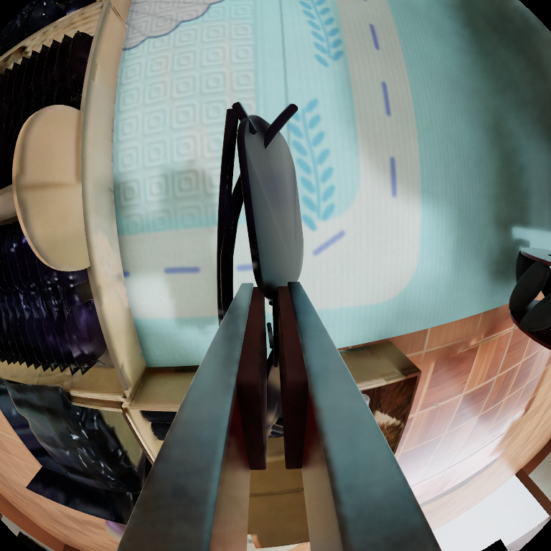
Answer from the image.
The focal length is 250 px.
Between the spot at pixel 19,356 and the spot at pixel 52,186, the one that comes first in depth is the spot at pixel 52,186.
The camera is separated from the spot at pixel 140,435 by 0.17m.
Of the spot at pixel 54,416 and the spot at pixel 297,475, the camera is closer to the spot at pixel 54,416.
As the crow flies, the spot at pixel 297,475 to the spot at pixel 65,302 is 0.29m.
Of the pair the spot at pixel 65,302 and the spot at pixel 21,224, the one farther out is the spot at pixel 65,302.
